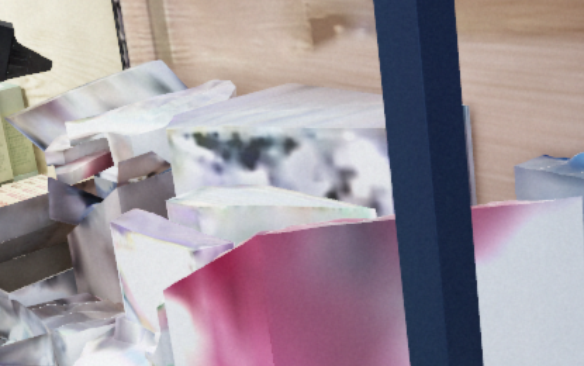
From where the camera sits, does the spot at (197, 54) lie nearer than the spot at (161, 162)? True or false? false
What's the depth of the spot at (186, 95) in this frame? Approximately 1329 mm.
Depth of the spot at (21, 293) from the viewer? It's 1263 mm away.
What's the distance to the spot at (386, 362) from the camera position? Roughly 906 mm.
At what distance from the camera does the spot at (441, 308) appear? About 665 mm.
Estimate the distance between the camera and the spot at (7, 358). It's 1130 mm away.
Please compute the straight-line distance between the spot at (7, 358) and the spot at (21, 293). ~144 mm
